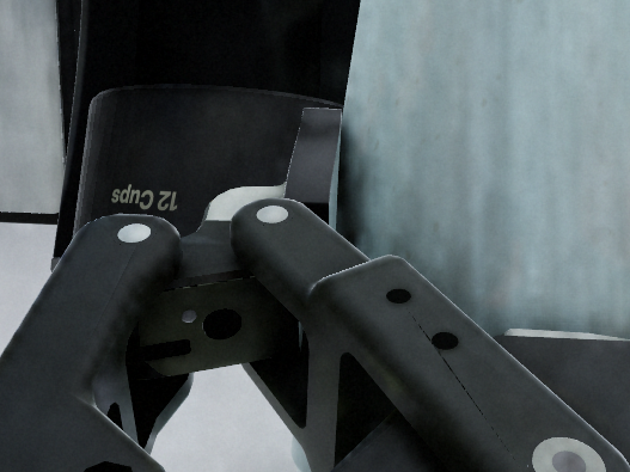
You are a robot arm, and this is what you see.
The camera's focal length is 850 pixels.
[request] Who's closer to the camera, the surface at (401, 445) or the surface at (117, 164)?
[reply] The surface at (401, 445) is nearer the lens.
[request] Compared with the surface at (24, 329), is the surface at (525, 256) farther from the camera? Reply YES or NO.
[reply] YES
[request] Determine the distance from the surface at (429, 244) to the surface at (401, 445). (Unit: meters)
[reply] Approximately 0.048 m.
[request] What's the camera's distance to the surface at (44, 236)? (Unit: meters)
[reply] It's 0.743 m away.
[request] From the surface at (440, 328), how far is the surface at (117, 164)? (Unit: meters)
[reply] I'd say 0.328 m.
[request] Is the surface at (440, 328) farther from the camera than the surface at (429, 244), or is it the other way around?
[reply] Probably the surface at (429, 244).
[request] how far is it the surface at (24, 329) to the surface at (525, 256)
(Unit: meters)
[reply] ~0.066 m
